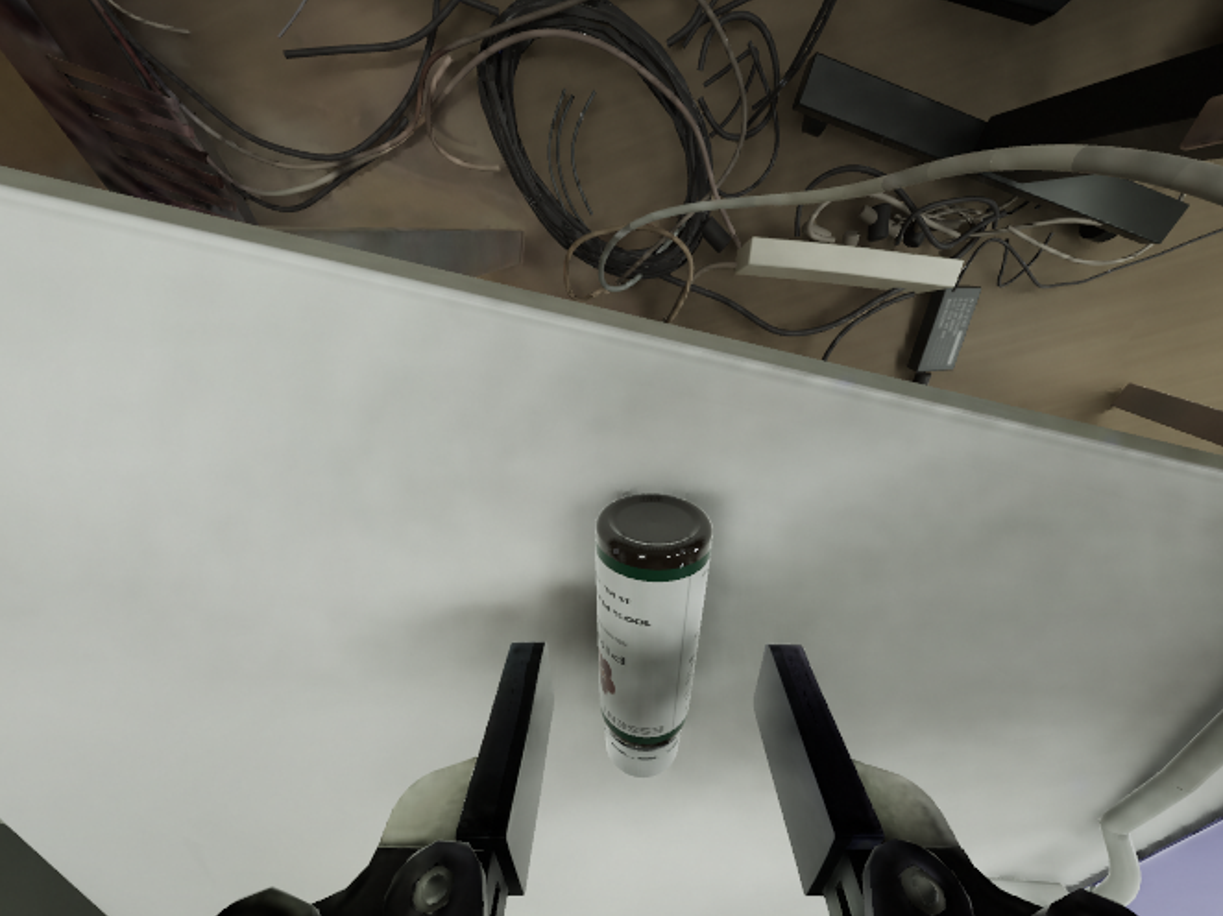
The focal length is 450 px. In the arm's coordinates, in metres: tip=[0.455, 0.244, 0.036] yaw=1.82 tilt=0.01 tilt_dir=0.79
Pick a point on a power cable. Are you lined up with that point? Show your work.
Power cable: pixel (1214, 180)
Spot straight below the gripper: (650, 605)
Gap right in the picture ≈ 0.183 m
Gap up in the picture ≈ 0.097 m
Picture right, in the arm's axes = (cos(yaw), sin(yaw)) = (cos(1.82), sin(1.82)) = (-0.247, 0.969)
Picture up, in the arm's axes = (-sin(yaw), cos(yaw)) = (-0.969, -0.247)
Move = gap right × picture right + gap up × picture up = 0.183 × (-0.247, 0.969) + 0.097 × (-0.969, -0.247) = (-0.139, 0.153) m
New position = tip + move = (0.455, 0.244) + (-0.139, 0.153) = (0.316, 0.397) m
Length of the move = √((-0.139)² + 0.153²) = 0.207 m
Lined up (within 0.02 m)? 0.207 ≥ 0.02, so no
